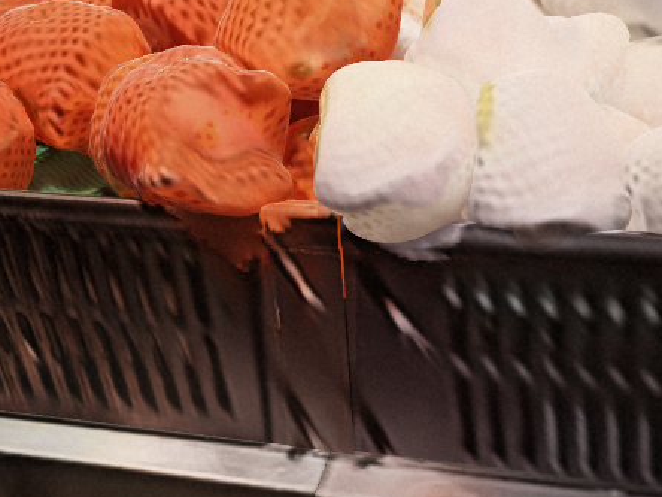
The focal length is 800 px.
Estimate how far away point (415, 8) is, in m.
0.502
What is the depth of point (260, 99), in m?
0.403
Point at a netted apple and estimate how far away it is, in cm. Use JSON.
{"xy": [185, 126], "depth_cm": 38.9}
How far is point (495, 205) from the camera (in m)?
0.382
